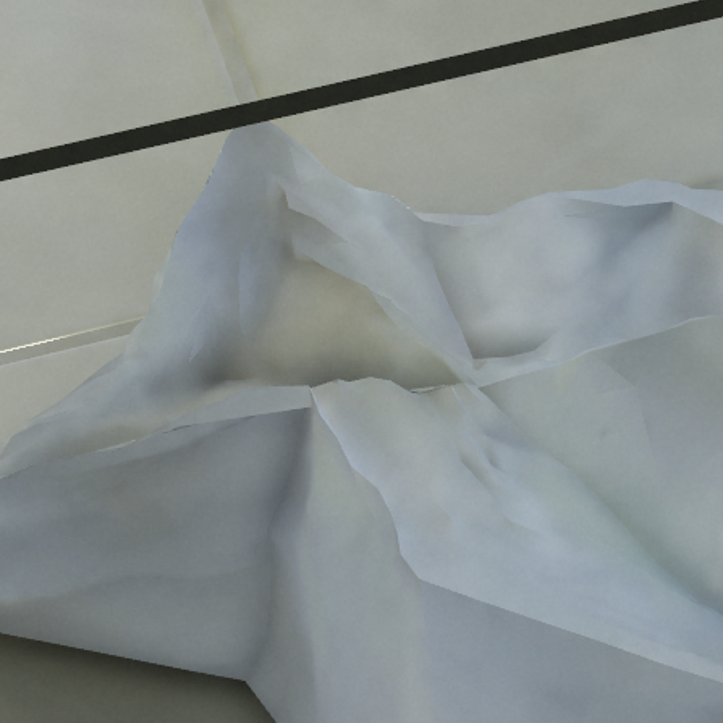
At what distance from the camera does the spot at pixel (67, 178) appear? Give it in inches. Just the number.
18.6

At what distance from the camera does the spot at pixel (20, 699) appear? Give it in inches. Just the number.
15.5

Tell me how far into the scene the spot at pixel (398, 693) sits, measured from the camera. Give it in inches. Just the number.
13.2

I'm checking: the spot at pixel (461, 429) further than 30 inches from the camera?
no

